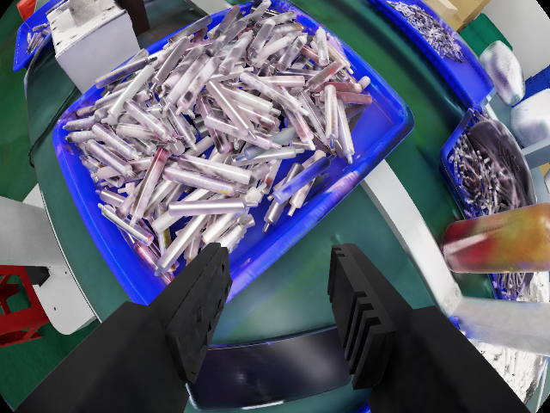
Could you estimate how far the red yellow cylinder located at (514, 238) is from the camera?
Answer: 13.3 cm
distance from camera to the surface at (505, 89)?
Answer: 37.7 cm
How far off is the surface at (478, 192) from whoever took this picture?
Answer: 22.6 cm
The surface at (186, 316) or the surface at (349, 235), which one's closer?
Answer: the surface at (186, 316)
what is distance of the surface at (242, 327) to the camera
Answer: 18.8 cm
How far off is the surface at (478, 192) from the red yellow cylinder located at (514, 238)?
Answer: 11.6 cm
